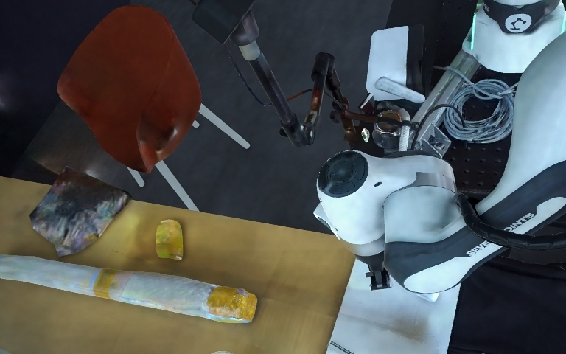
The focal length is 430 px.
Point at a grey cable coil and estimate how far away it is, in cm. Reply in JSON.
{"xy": [471, 91], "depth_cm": 85.4}
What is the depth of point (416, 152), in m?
0.563
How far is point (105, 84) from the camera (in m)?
1.974
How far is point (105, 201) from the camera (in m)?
1.198
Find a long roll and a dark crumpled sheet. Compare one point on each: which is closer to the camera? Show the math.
Long roll: pixel (130, 287), depth ≈ 96.4 cm
Dark crumpled sheet: pixel (91, 204), depth ≈ 122.4 cm
Depths: 96.4 < 122.4
Closer to the camera: long roll
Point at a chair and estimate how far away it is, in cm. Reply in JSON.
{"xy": [149, 117], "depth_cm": 155.1}
